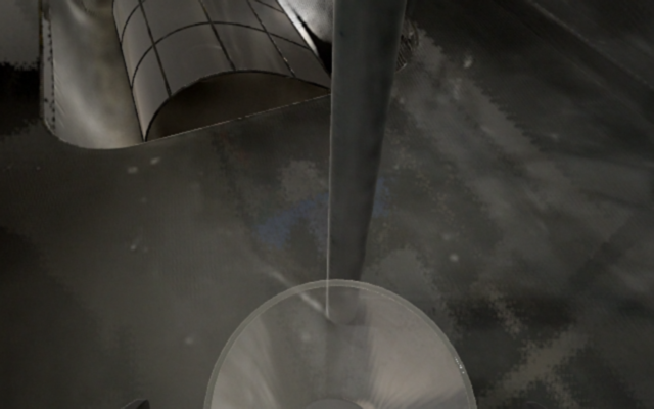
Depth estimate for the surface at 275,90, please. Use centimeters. 52.6 cm
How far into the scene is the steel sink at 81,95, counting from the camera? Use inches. 17.4 in
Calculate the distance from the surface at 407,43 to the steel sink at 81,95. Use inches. 13.3 in
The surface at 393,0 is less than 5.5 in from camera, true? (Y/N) Y
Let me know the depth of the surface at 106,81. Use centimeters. 51.5 cm
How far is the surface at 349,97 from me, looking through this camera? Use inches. 4.1 in
